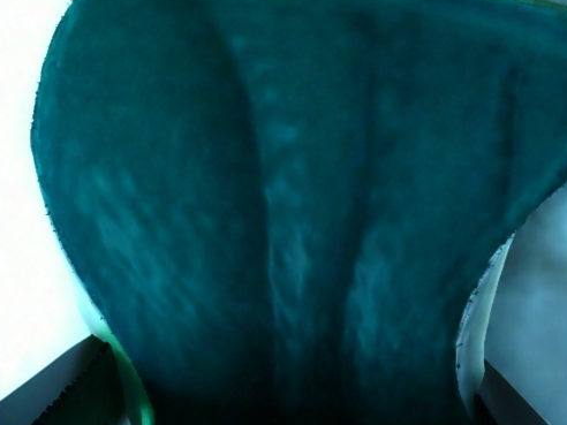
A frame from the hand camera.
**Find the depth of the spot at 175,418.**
Approx. 2.9 in.

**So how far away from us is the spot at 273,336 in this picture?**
Approx. 2.8 in.

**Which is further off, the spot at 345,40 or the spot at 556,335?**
The spot at 556,335.

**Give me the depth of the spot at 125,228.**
Approx. 2.8 in.

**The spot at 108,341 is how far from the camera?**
Approx. 3.4 in.

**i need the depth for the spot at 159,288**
Approx. 2.8 in.

